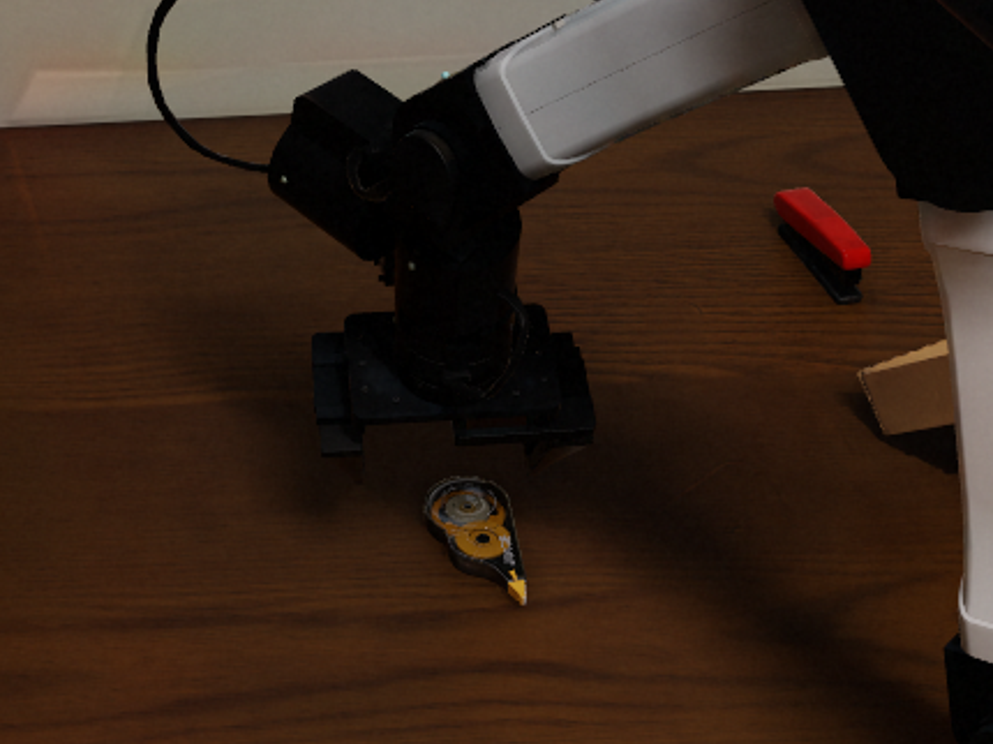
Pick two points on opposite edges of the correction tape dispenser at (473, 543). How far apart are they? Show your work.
Real span ≈ 3.9 cm
Opposite edges: (445, 550), (517, 534)
Apparent span = √((517 - 445)² + (550 - 534)²) = 74 px
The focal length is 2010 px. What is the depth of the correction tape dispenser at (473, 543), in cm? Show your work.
Distance = focal length × real span / apparent span = 2010 × 3.9 / 74 = 105.9 cm
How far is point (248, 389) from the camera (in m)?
1.206
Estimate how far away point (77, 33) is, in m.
1.437
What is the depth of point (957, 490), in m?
1.109
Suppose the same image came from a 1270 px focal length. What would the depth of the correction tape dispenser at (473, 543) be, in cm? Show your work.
Distance = focal length × real span / apparent span = 1270 × 3.9 / 74 = 66.9 cm
